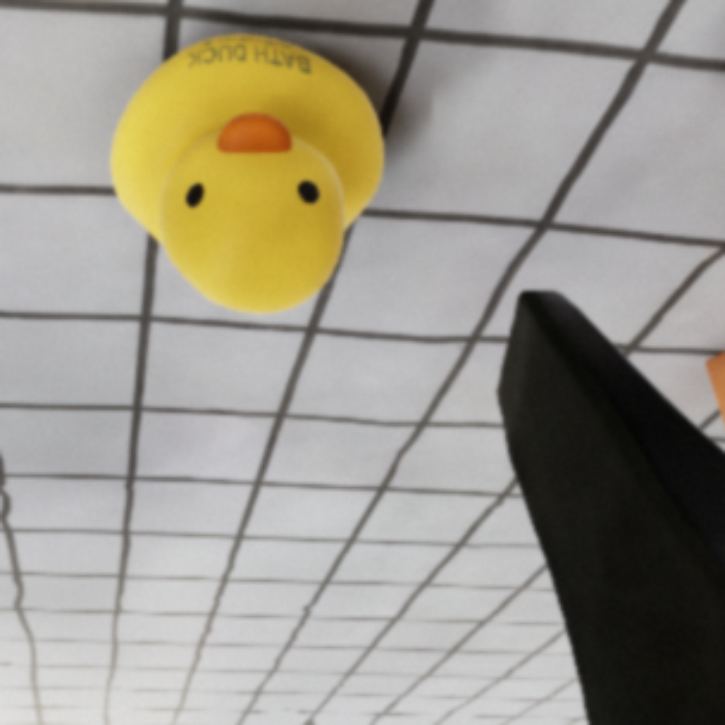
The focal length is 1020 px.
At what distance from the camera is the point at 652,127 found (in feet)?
0.617

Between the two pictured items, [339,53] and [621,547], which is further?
[339,53]

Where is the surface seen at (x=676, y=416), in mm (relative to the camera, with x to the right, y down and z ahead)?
(34, 5, 119)

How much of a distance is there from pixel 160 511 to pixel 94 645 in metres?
0.171

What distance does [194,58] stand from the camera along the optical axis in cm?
15.3

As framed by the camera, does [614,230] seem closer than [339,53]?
No

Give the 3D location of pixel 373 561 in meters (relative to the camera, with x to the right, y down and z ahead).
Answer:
(0.002, 0.071, 0.397)

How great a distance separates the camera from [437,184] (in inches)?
7.83

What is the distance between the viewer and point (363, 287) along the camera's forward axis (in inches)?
9.02

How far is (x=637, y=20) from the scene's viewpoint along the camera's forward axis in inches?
6.51

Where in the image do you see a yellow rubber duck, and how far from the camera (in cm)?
(284, 191), 14.2 cm

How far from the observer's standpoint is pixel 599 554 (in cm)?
12.2

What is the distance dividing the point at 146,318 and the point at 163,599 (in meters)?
0.220

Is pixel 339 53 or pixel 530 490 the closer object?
pixel 530 490

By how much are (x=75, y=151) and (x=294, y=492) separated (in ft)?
0.570

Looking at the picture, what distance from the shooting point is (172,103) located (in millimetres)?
153

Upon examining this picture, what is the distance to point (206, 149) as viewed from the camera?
146 mm

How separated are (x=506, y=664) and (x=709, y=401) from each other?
28.2 centimetres
